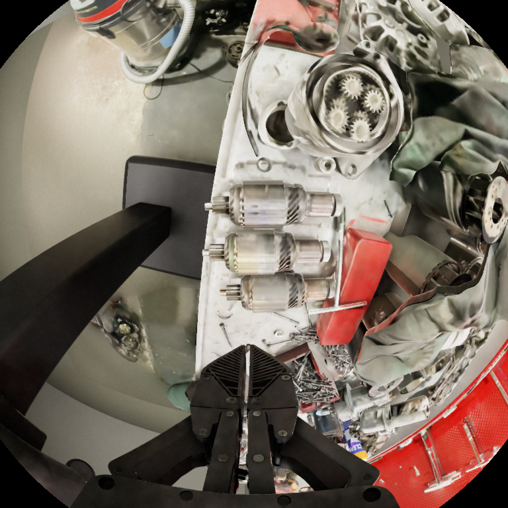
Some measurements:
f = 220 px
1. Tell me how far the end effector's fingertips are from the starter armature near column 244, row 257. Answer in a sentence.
The Euclidean distance from the gripper fingertips to the starter armature near column 244, row 257 is 12.2 centimetres.
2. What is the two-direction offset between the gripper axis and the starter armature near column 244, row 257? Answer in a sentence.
The sideways and vertical offset from the gripper's axis to the starter armature near column 244, row 257 is 0.6 centimetres left and 7.4 centimetres up.
